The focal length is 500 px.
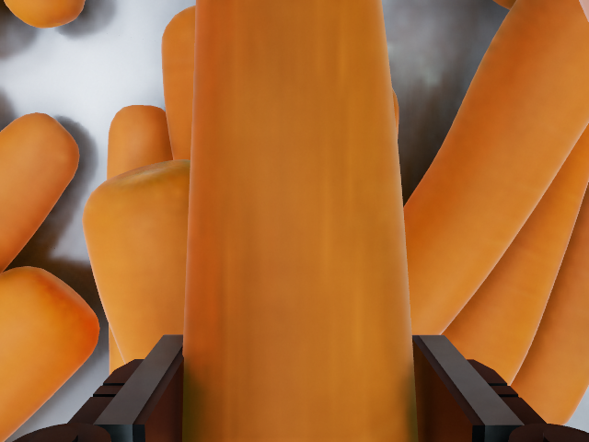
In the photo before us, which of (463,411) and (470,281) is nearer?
(463,411)

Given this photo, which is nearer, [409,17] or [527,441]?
[527,441]

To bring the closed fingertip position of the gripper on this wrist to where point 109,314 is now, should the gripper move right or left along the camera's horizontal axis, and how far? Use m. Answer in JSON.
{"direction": "left", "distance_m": 0.054}

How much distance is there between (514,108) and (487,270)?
0.06m

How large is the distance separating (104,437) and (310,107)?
0.05 meters

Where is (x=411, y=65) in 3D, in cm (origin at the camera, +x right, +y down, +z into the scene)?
(4.7, -6.3, 20.1)

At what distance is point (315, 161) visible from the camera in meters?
0.07

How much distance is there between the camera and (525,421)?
0.234ft

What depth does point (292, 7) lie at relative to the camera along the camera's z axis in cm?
7.2

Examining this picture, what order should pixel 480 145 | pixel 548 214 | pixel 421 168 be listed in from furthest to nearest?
pixel 421 168 → pixel 548 214 → pixel 480 145

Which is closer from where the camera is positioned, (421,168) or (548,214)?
(548,214)

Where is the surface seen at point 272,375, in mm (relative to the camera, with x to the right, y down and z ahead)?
(-3, 22, 71)

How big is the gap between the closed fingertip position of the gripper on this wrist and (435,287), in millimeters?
91

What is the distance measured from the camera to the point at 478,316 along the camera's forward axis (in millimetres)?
188

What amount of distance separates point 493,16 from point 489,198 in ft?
0.29

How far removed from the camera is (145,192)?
13.1 centimetres

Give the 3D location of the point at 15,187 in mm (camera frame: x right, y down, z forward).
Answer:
(-93, -11, 165)

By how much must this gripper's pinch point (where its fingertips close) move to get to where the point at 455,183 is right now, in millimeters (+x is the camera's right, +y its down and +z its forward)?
(51, -45, 68)

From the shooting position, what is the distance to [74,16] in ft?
0.55

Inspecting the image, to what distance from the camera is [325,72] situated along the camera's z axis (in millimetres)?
73

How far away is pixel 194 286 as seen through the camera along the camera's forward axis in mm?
79

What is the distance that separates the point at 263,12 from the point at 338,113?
0.02 metres

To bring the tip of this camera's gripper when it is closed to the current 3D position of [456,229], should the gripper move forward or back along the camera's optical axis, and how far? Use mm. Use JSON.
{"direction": "forward", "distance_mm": 70}

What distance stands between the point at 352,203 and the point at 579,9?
0.351ft

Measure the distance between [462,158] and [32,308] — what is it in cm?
15.0

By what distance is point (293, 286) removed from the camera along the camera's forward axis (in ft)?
0.23

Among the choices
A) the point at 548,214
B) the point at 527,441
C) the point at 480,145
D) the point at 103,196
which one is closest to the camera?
the point at 527,441
